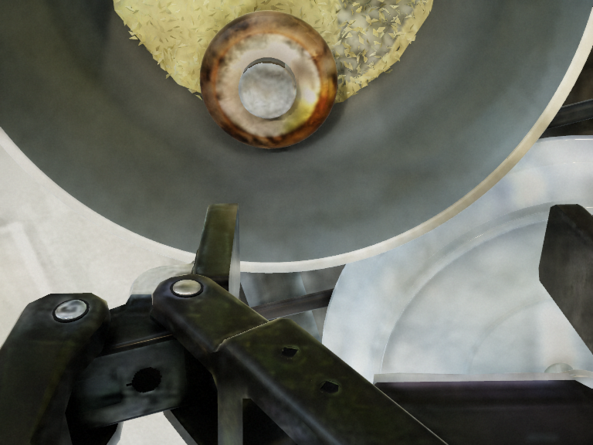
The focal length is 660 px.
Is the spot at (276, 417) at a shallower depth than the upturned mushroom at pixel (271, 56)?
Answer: yes
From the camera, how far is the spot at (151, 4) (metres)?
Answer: About 0.287 metres.
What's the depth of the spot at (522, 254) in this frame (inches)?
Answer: 12.5 inches.
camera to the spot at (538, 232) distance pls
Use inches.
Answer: Roughly 12.3 inches from the viewpoint.
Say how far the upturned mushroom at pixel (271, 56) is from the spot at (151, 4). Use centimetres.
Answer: Estimated: 6.1 centimetres.
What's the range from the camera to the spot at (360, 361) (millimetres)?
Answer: I'd estimate 349 millimetres.
